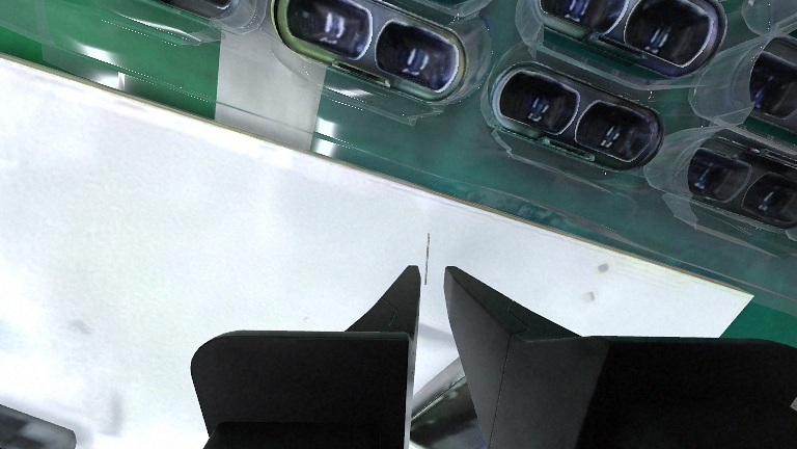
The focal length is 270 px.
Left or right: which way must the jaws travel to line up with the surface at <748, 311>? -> right
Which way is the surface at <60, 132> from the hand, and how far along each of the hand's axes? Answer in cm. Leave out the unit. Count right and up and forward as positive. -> [-14.5, 5.6, 1.4]
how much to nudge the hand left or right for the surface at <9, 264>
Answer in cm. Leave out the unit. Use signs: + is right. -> -19.1
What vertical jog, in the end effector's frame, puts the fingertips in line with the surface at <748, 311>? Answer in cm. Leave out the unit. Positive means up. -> -3.3
